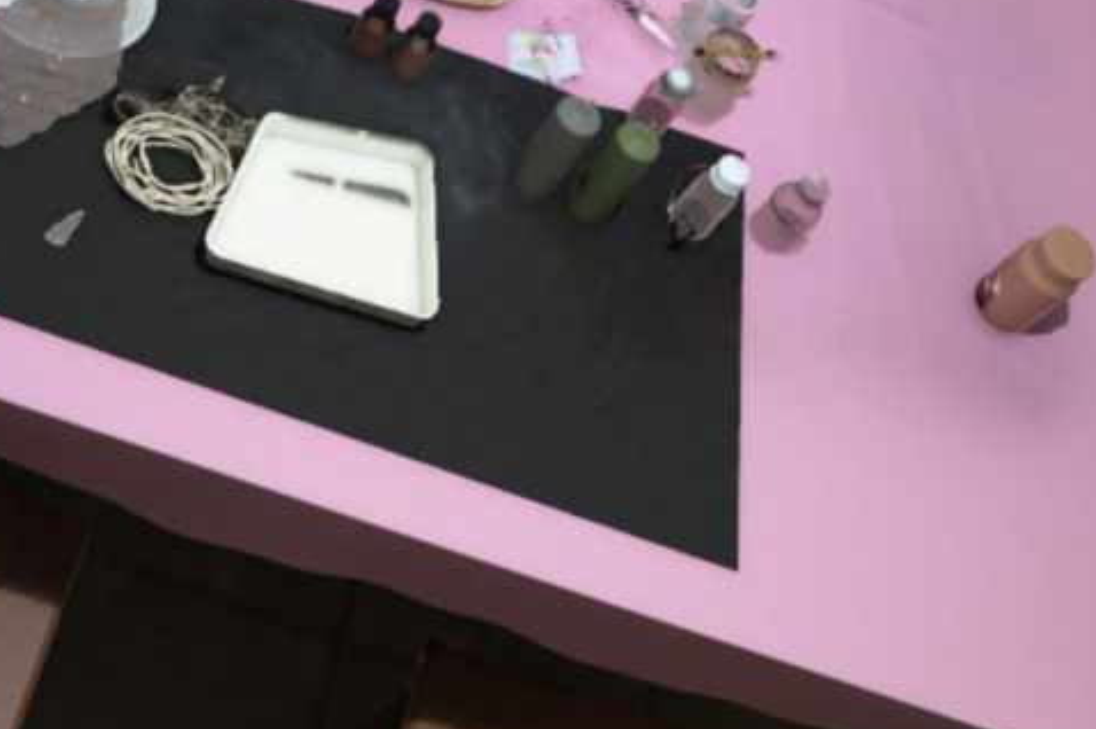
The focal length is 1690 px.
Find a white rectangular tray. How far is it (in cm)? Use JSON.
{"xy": [354, 253], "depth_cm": 129.9}
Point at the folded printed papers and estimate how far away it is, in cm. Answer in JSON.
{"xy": [539, 56], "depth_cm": 145.5}
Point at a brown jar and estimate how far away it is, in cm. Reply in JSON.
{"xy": [1019, 273], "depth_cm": 144.9}
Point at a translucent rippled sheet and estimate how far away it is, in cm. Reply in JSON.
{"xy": [21, 60], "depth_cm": 123.0}
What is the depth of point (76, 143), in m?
1.261
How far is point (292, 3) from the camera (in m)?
1.392
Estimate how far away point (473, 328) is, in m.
1.308
